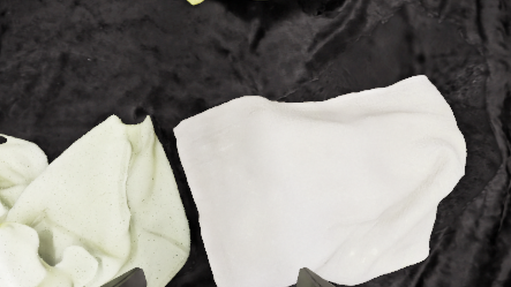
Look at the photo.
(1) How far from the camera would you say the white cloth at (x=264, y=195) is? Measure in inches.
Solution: About 11.7 in.
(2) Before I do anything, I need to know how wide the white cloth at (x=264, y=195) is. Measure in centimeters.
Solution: I'd put it at 17.5 cm.
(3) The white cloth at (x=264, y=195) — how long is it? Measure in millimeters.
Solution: close to 250 mm
